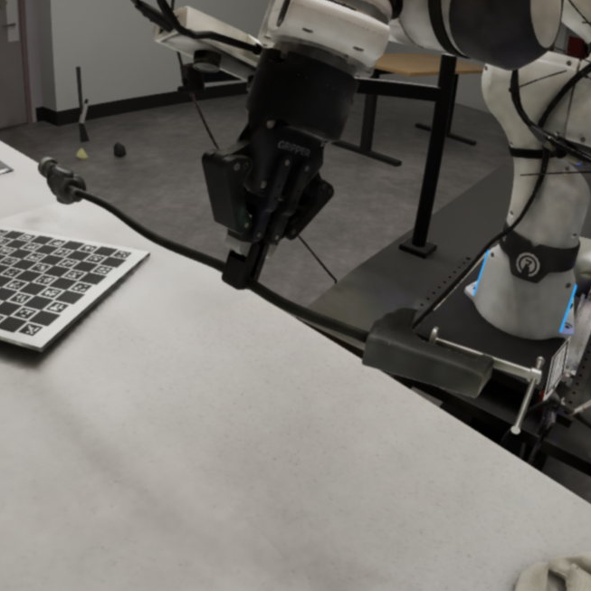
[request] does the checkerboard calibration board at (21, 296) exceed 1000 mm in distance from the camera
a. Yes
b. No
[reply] b
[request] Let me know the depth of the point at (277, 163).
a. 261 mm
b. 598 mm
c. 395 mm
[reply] c
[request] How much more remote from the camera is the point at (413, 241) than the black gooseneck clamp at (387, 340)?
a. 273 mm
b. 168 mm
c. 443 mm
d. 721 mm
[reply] d
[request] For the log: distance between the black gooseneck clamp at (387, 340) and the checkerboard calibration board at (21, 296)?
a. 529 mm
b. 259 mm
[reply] a
